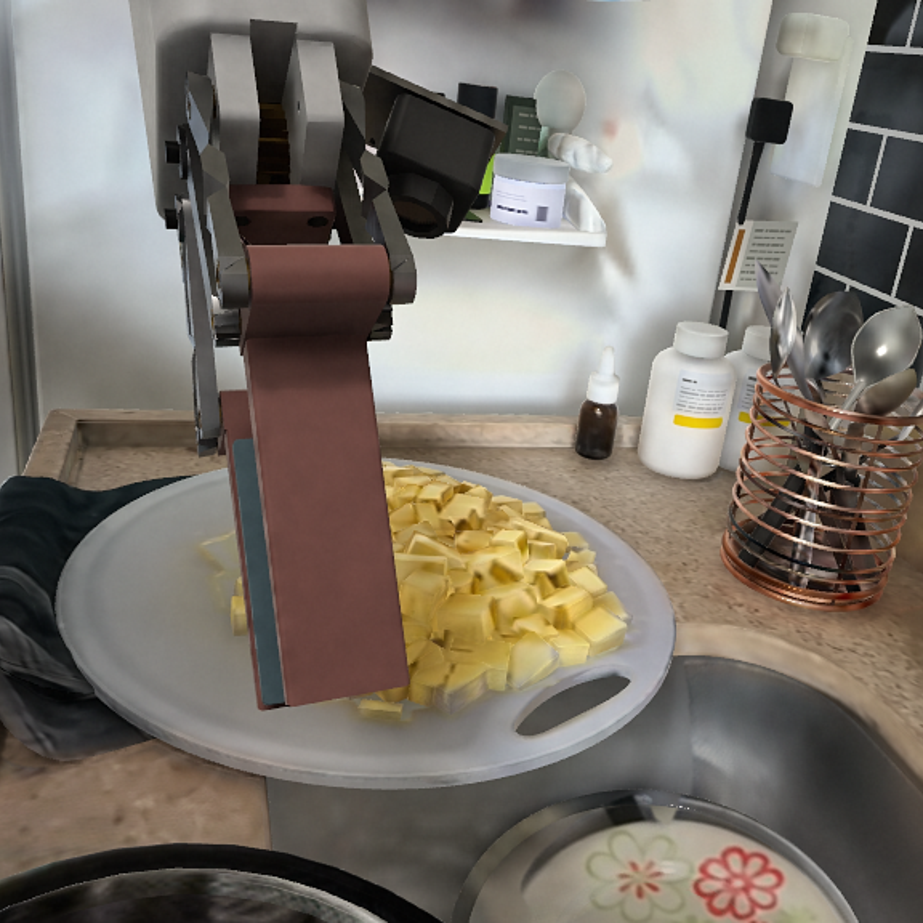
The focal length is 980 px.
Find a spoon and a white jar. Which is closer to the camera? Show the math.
Spoon: pixel (787, 330), depth ≈ 61.3 cm
White jar: pixel (534, 213), depth ≈ 70.7 cm
Compare the depths: 61.3 < 70.7
Closer: spoon
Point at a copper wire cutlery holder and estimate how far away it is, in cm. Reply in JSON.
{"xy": [824, 590], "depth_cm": 60.6}
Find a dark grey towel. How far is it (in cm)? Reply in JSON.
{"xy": [44, 705], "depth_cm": 41.2}
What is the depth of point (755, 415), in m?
0.624
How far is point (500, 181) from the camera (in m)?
0.708
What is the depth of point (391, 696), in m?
0.444
